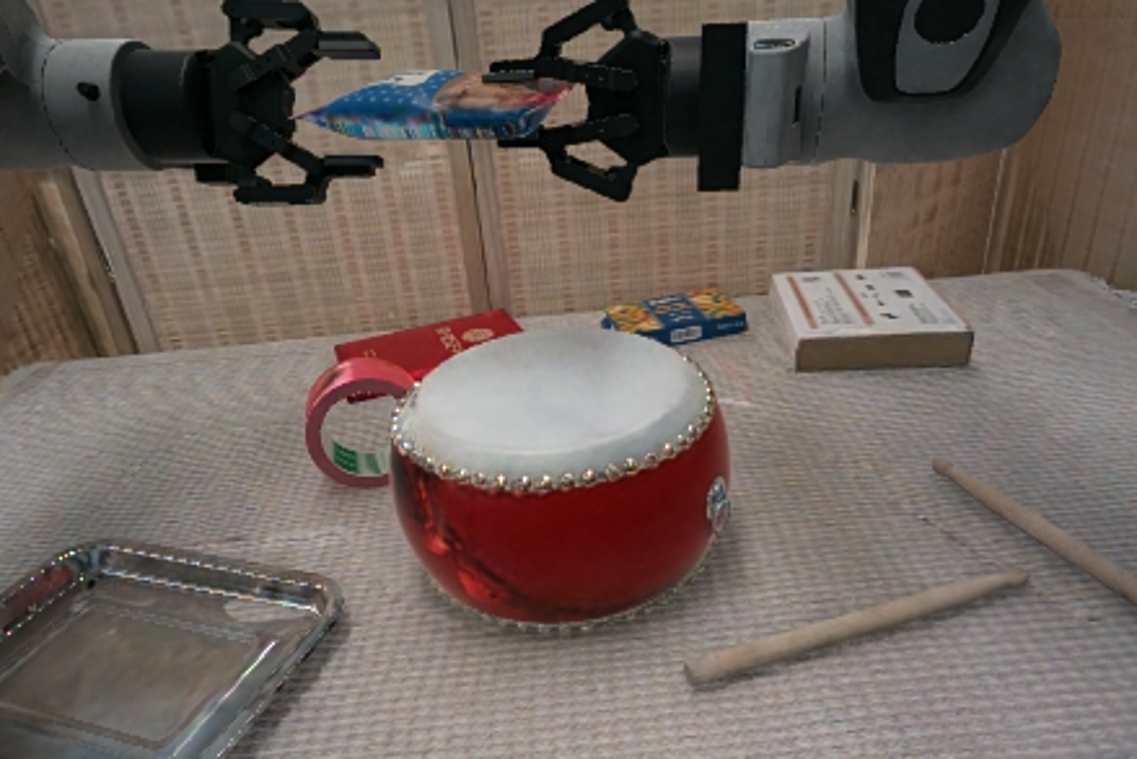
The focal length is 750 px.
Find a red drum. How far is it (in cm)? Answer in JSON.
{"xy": [529, 498], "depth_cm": 43.2}
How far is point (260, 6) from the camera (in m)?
0.514
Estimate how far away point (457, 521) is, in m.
0.449
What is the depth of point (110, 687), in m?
0.472
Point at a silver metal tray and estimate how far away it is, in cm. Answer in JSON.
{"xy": [112, 685], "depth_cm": 47.4}
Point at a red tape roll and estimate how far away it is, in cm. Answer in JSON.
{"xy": [340, 467], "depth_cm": 64.3}
